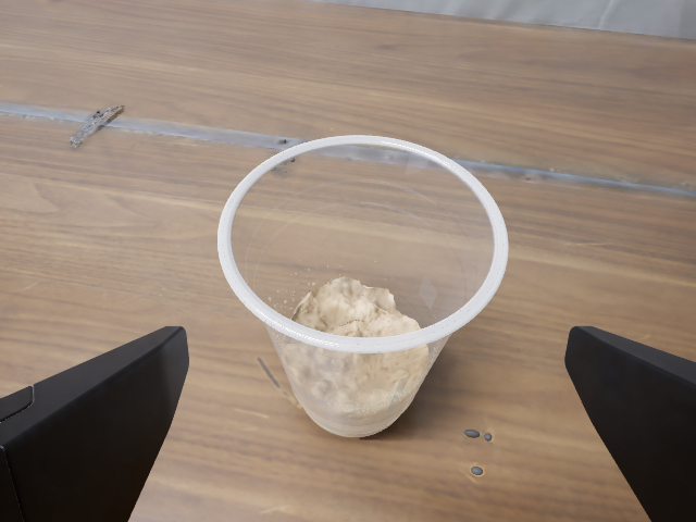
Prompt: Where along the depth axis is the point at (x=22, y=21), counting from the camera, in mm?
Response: That's 507 millimetres.

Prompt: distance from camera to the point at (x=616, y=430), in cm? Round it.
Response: Depth: 9 centimetres.

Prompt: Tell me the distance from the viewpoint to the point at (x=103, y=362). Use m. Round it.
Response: Roughly 0.08 metres from the viewpoint.

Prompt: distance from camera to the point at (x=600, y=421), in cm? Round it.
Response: Depth: 10 centimetres.

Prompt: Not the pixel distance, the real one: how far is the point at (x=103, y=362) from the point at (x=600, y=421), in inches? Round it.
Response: Approximately 4 inches.

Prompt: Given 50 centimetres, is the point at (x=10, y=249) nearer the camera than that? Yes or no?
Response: yes

